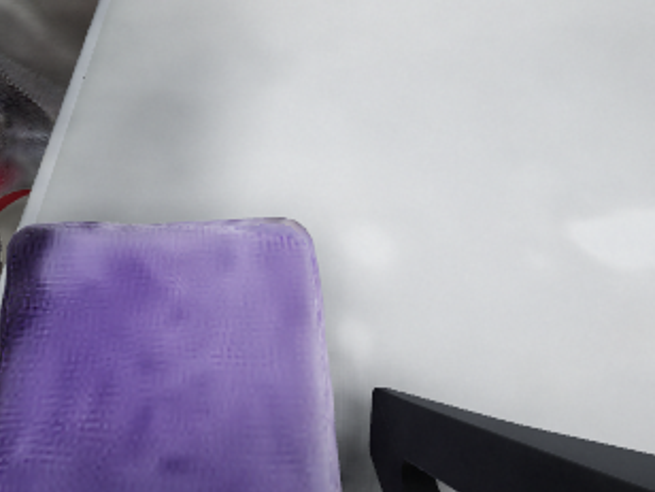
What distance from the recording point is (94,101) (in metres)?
0.131

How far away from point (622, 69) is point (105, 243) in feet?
0.576

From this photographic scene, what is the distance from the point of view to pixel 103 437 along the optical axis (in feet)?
0.245

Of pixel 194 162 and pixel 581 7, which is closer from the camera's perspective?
pixel 194 162

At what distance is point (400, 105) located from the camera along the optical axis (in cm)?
15.6

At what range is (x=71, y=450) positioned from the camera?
0.072 m

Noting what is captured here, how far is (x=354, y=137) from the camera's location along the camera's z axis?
147 mm

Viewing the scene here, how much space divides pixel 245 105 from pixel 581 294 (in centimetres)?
10.0

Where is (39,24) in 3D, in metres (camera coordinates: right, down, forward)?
(-0.248, -0.192, 0.346)

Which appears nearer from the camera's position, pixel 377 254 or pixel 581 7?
pixel 377 254

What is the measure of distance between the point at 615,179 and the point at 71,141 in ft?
0.510

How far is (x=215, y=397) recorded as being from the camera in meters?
0.083

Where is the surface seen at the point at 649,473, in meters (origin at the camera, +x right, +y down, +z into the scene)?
(0.027, 0.020, 0.054)

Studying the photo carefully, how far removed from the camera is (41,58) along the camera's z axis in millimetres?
377

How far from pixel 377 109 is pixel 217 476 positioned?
4.50 inches

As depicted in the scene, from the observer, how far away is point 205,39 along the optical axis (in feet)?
0.500

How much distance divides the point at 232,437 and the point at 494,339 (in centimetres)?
7.1

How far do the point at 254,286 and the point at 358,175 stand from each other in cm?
5.9

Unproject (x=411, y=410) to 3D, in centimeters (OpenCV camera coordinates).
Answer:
(1.1, 2.6, 8.6)

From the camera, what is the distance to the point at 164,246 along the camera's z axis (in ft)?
0.302
